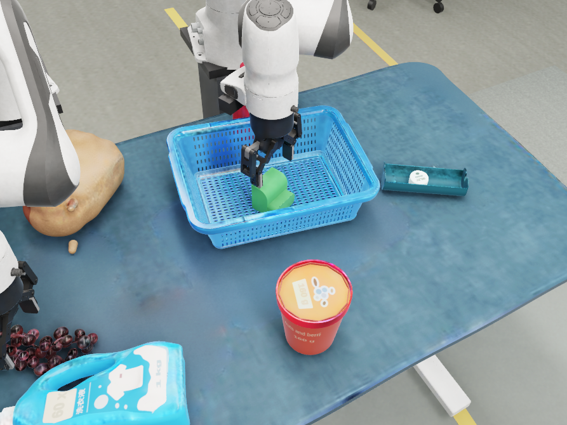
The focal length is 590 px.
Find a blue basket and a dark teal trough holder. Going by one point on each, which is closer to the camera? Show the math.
Blue basket: pixel (204, 225), depth: about 98.3 cm
Dark teal trough holder: pixel (395, 176), depth: about 124.9 cm
Compare the depths: 98.3 < 124.9
Closer: blue basket
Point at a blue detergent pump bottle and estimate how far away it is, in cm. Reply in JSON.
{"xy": [121, 401], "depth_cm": 80.2}
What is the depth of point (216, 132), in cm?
115.6
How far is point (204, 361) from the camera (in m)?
0.933
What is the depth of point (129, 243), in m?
1.071
